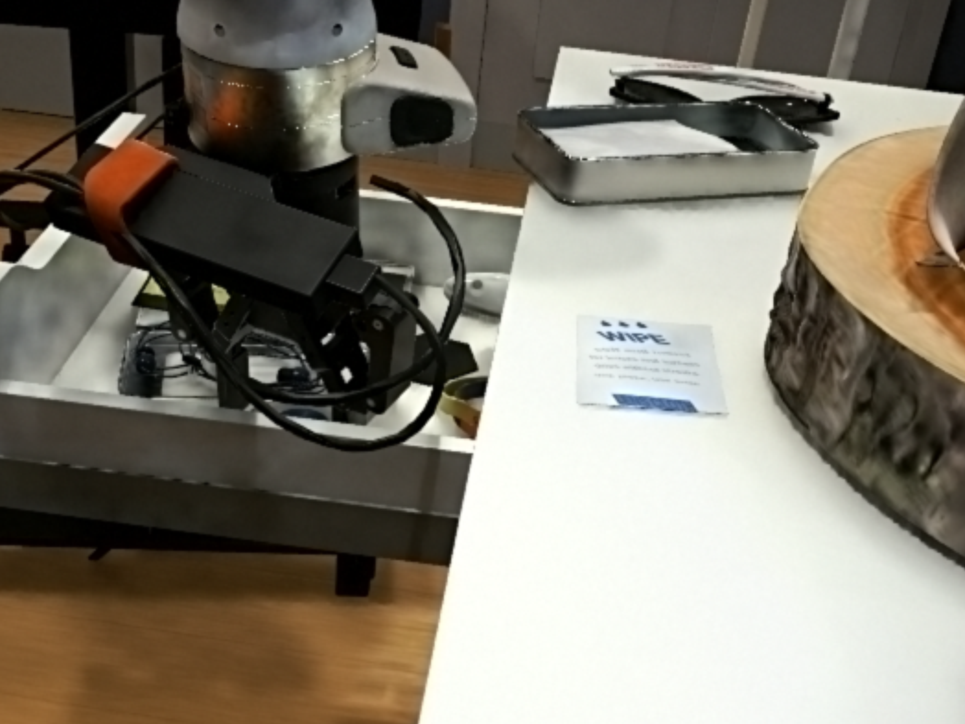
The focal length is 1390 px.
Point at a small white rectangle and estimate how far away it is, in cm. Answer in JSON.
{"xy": [638, 358], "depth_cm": 57.8}
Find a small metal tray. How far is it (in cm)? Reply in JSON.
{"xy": [774, 155], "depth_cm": 73.3}
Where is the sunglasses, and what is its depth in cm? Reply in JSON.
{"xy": [792, 113], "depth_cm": 85.8}
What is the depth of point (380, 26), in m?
1.234
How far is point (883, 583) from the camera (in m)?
0.462
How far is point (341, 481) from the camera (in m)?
0.693
